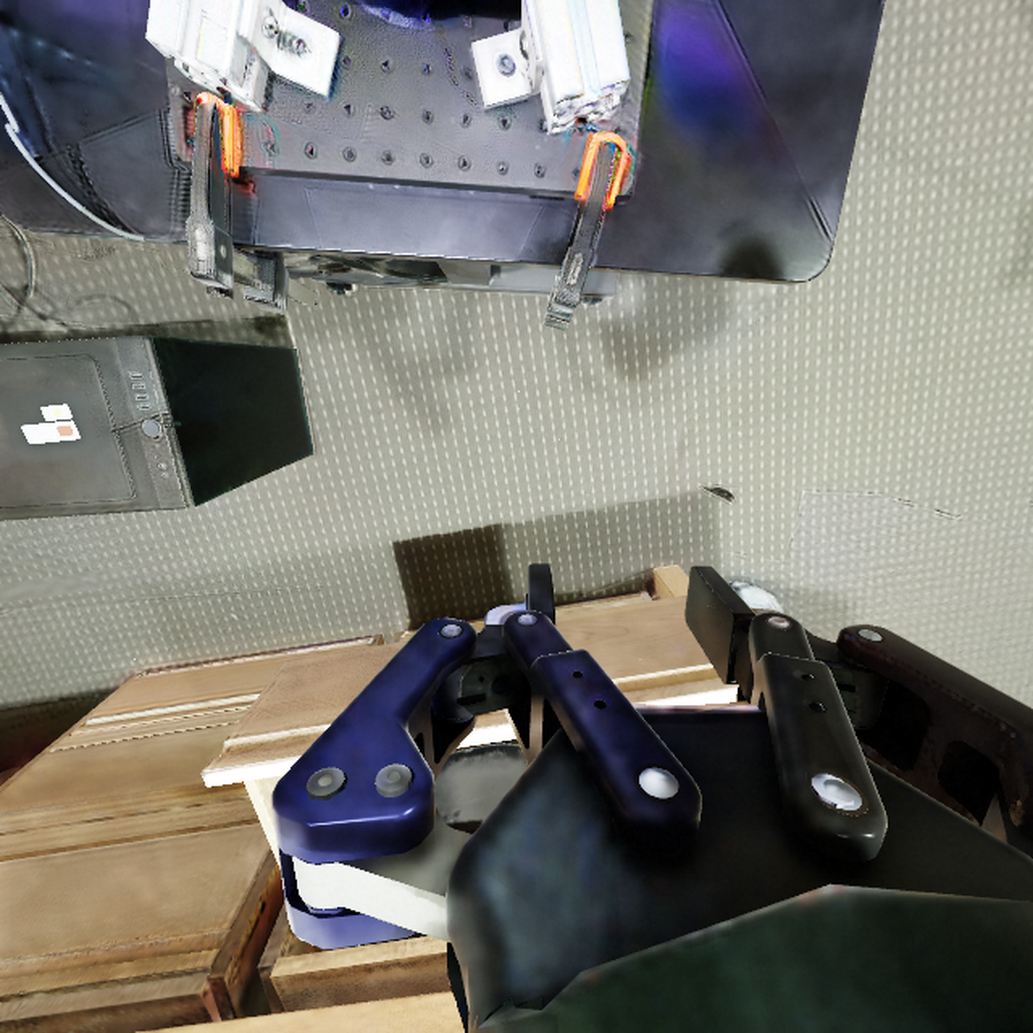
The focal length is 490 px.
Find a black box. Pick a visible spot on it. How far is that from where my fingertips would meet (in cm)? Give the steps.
Where the fingertips would meet: pixel (616, 584), depth ≈ 17.1 cm
Black box: pixel (168, 407), depth ≈ 66.1 cm
Ahead = object depth - fingertip depth = 66.1 - 17.1 = 49.0 cm
Right of the fingertips ≈ -50.5 cm
Down from the fingertips ≈ -17.1 cm
Distance = √(ahead² + right² + down²) = √(49.0² + (-50.5)² + (-17.1)²) = 72.4 cm
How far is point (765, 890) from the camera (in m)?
0.062
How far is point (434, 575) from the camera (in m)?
1.234
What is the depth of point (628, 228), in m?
0.358
